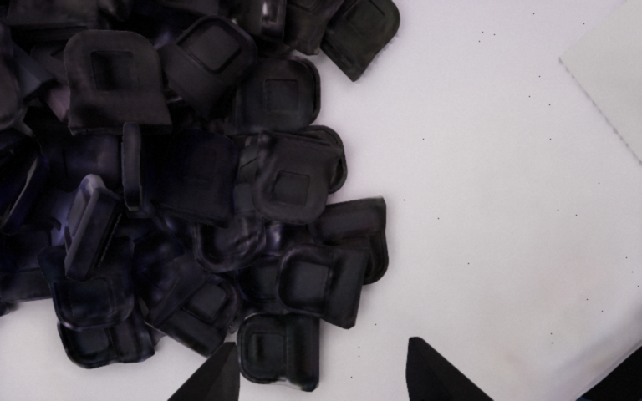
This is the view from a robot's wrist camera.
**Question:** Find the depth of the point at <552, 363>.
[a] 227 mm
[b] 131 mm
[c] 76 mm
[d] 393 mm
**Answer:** [a] 227 mm

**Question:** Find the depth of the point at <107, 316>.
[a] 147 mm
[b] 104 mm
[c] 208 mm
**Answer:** [c] 208 mm

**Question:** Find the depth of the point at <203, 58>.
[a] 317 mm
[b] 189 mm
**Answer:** [b] 189 mm

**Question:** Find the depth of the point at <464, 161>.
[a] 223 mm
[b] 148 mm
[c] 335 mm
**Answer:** [a] 223 mm

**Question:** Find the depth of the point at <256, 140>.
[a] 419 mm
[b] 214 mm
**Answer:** [b] 214 mm

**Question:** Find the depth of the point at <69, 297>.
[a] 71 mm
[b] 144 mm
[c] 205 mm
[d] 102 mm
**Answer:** [c] 205 mm

